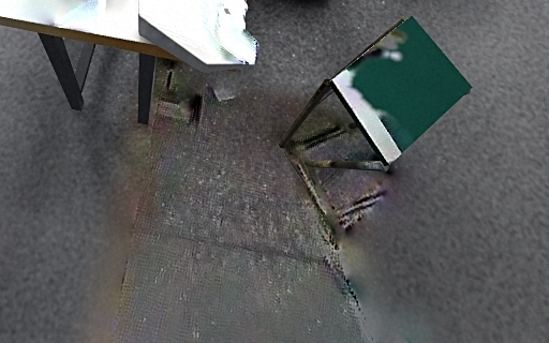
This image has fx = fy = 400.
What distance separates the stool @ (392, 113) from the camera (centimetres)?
116.2
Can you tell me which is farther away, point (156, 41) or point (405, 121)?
point (405, 121)
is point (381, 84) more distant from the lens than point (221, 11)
Yes
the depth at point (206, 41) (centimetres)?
65.4
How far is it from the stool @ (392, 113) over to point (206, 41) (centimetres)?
64.0
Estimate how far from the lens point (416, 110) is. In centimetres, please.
118.0
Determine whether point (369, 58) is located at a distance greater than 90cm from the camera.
Yes
